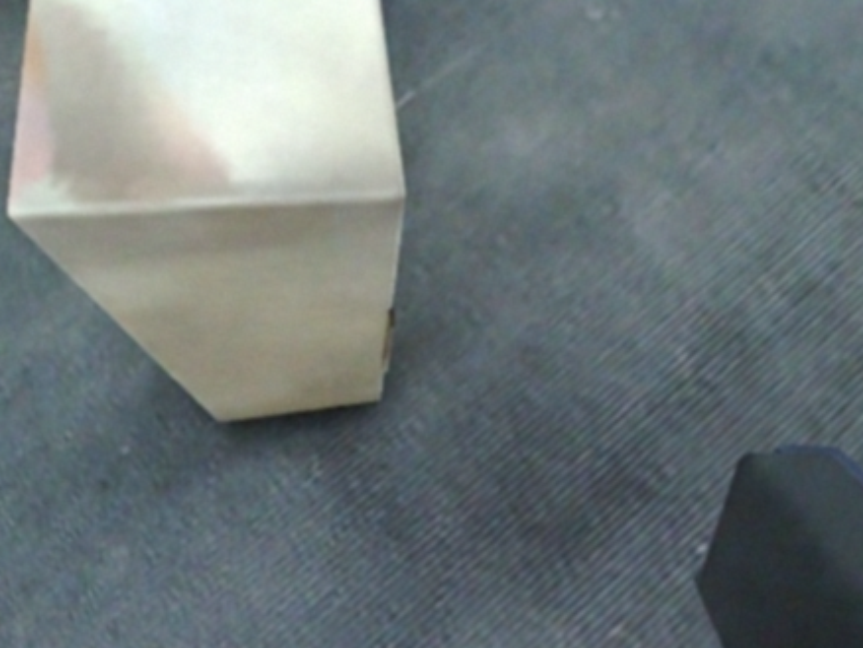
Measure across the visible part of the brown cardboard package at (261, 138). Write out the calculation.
True size ~ 5.5 cm
Endpoints: (15, 138), (397, 138)
Size in the image = 397 - 15 = 382 px
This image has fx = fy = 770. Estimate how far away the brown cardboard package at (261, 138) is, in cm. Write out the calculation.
Depth = focal length * true size / size in the image = 770 * 5.5 / 382 = 11.1 cm
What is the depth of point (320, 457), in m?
0.248
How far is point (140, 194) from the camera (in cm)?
10.8
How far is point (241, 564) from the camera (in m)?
0.238
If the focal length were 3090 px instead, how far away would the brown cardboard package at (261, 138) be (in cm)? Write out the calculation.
Depth = focal length * true size / size in the image = 3090 * 5.5 / 382 = 44.5 cm
